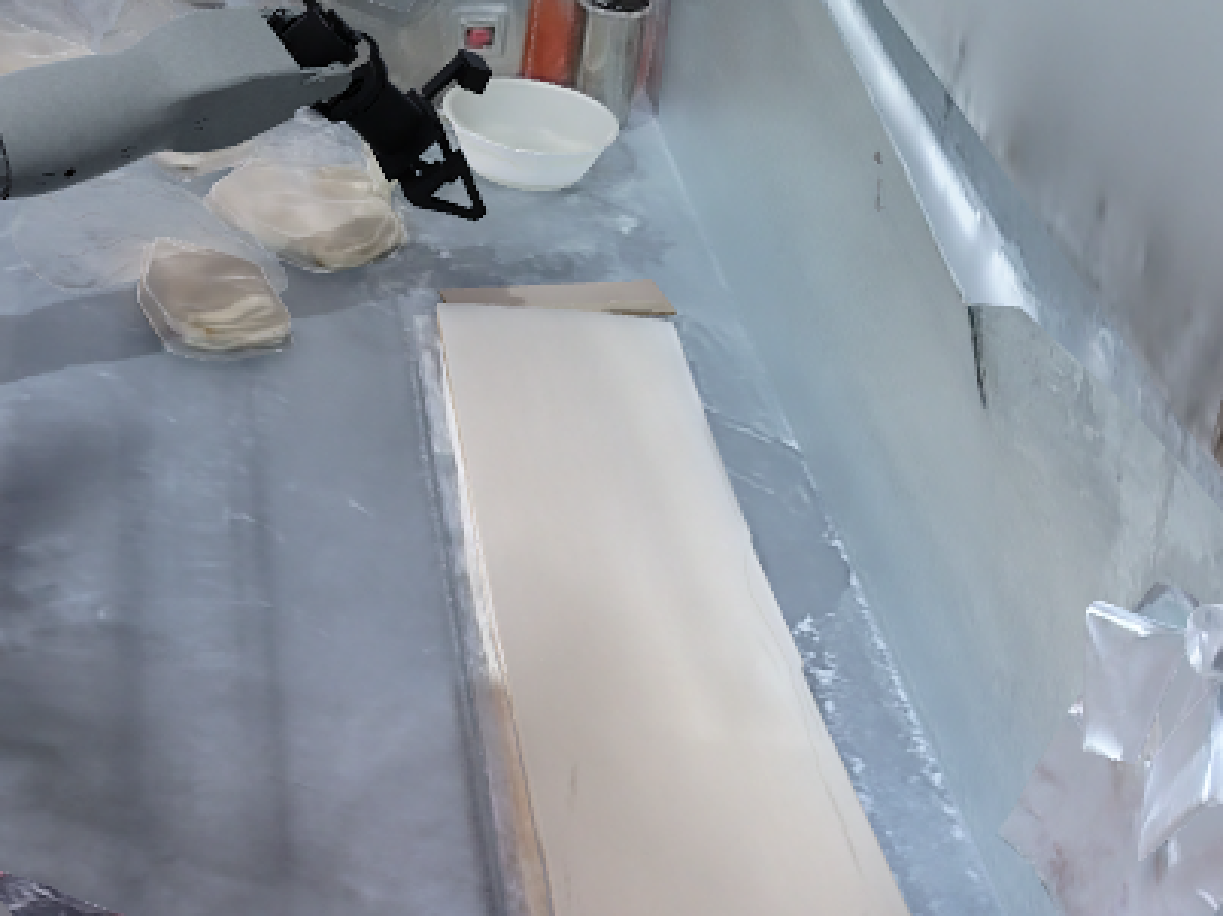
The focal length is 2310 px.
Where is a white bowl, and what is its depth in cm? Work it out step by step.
Location: (550, 131)
Endpoints: (455, 134), (618, 134)
Span in the image = 618 - 455 = 163 px
Real span: about 18.4 cm
Distance from the camera = focal length * real span / span in the image = 2310 * 18.4 / 163 = 260.8 cm
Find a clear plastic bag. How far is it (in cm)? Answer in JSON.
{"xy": [1157, 781], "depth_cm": 134.7}
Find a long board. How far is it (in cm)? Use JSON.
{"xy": [490, 690], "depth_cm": 172.4}
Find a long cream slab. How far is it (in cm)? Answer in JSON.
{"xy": [666, 665], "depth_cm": 177.0}
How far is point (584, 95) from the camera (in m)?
2.675
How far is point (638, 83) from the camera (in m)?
2.828
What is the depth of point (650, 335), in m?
2.230
